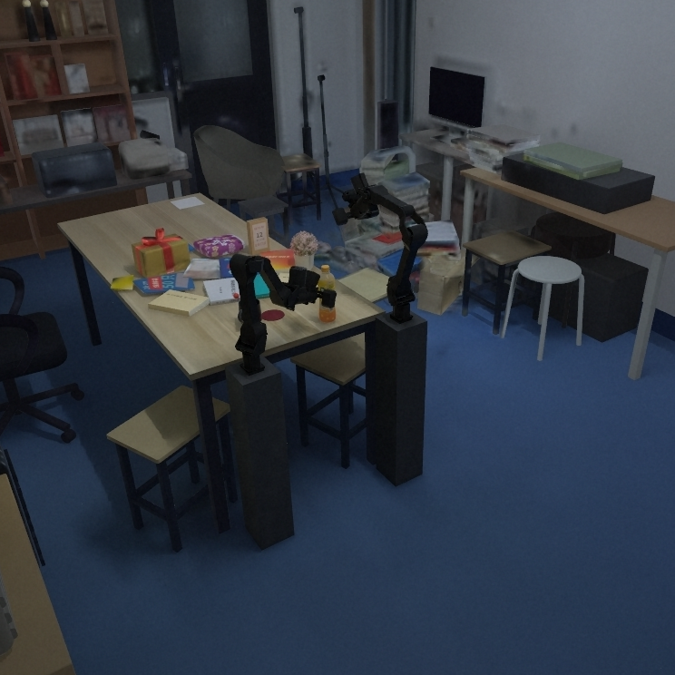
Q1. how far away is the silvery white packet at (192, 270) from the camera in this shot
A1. 3.00 metres.

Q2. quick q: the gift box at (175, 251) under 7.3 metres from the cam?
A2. Yes.

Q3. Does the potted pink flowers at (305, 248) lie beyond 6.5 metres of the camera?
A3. No.

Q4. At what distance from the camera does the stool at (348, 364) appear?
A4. 2.87 metres.

